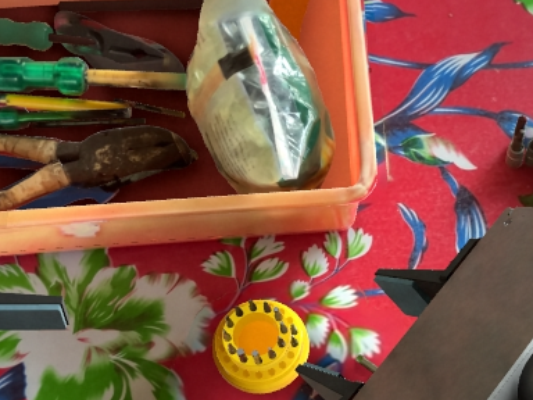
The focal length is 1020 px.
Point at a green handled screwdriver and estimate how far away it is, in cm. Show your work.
Position in the image: (74, 77)
Edge pixels: (81, 60), (81, 94)
Size in pixels = 94 - 60 = 34 px
Actual size ≈ 2.1 cm
Depth = focal length × actual size / size in pixels = 1020 × 2.1 / 34 = 63.0 cm
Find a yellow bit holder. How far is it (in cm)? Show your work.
Position in the image: (242, 338)
Edge pixels: (212, 346), (309, 346)
Size in pixels = 309 - 212 = 97 px
Actual size ≈ 5.5 cm
Depth = focal length × actual size / size in pixels = 1020 × 5.5 / 97 = 57.8 cm
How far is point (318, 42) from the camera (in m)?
0.663
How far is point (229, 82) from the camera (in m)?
0.591
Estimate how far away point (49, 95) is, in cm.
64.9
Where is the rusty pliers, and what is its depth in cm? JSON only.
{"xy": [139, 143], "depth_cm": 61.6}
